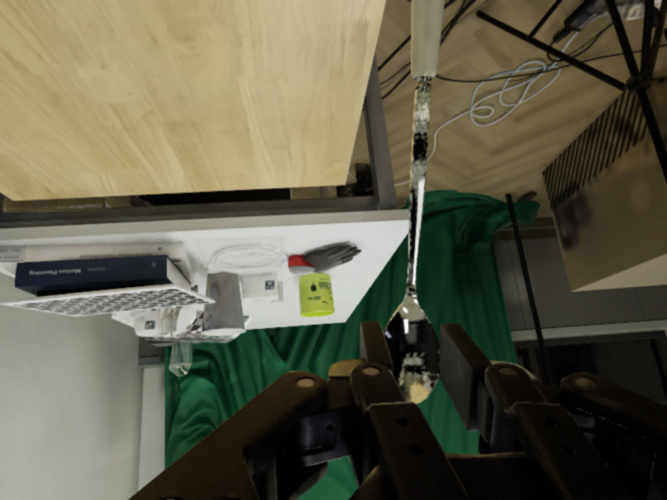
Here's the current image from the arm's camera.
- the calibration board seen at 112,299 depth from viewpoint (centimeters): 78.1
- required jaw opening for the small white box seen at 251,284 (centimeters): 8.2
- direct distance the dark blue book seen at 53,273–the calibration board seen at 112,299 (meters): 0.100
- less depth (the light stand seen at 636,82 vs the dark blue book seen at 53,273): dark blue book
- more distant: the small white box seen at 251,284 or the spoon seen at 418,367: small white box
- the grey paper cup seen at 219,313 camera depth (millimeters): 955
